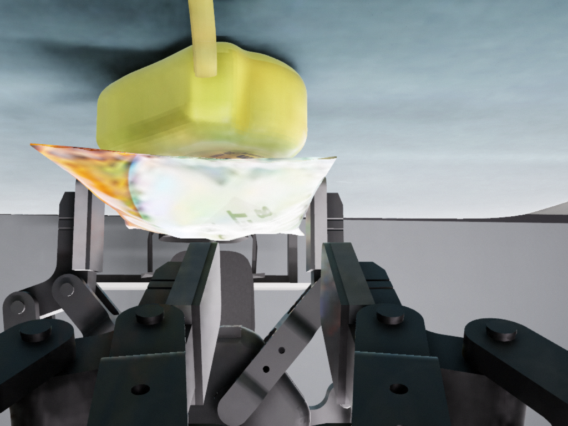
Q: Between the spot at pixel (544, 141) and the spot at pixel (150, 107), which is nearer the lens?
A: spot at pixel (150, 107)
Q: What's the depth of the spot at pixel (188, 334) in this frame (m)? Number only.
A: 0.119
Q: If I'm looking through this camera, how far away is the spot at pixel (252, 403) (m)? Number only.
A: 0.235
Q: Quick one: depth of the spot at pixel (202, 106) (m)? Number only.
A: 0.216
